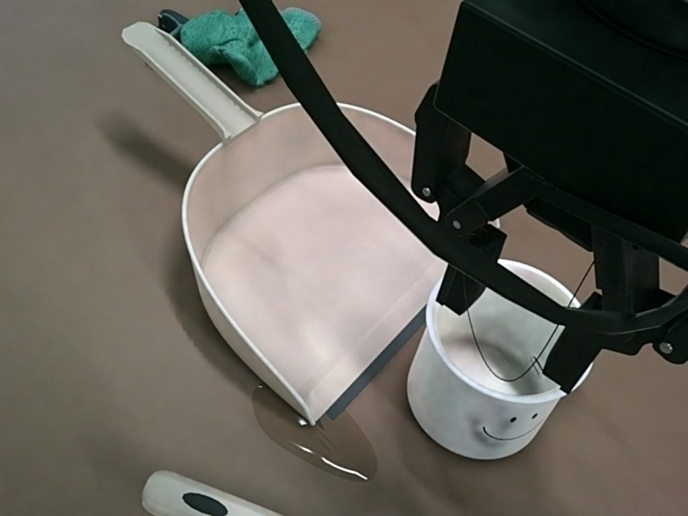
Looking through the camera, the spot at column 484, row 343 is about 0.495m away.
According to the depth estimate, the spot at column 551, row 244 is 0.566m from the camera.
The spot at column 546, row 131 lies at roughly 0.198m from the camera.
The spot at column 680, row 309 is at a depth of 0.202m.
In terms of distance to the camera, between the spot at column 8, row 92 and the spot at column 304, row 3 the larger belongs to the spot at column 304, row 3.
